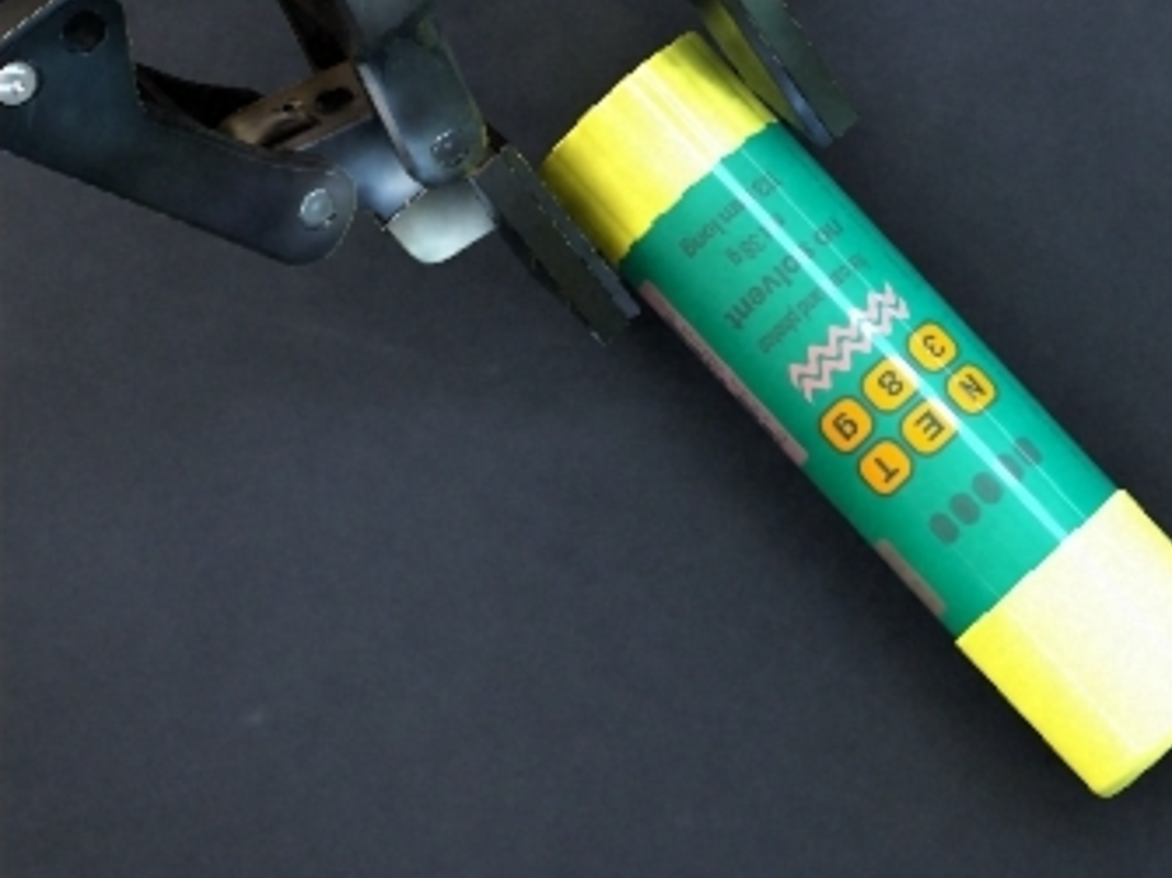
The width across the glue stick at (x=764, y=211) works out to 0.03 m.
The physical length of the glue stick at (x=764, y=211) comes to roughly 0.08 m.
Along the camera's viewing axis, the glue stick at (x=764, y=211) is 0.66 m out.
